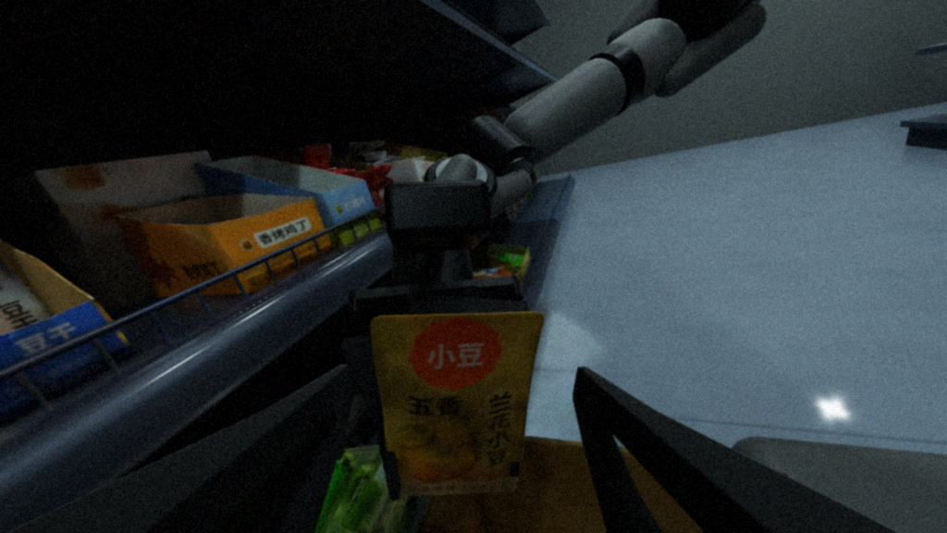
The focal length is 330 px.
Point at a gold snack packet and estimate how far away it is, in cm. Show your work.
Location: (463, 387)
Edge pixels: (381, 405), (528, 401)
Size in pixels = sqrt((528 - 381)**2 + (405 - 401)**2) = 147 px
Real size ~ 6.4 cm
Distance = focal length * real size / size in pixels = 330 * 6.4 / 147 = 14.4 cm
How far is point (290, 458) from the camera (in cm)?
50.0
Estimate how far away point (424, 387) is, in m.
0.135
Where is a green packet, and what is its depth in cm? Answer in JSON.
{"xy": [338, 512], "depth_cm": 42.6}
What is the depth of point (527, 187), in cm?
28.6
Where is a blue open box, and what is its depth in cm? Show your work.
Location: (356, 200)
Edge pixels: (197, 169), (370, 209)
Size in pixels = sqrt((370 - 197)**2 + (209 - 169)**2) = 178 px
Real size ~ 22.9 cm
Distance = focal length * real size / size in pixels = 330 * 22.9 / 178 = 42.5 cm
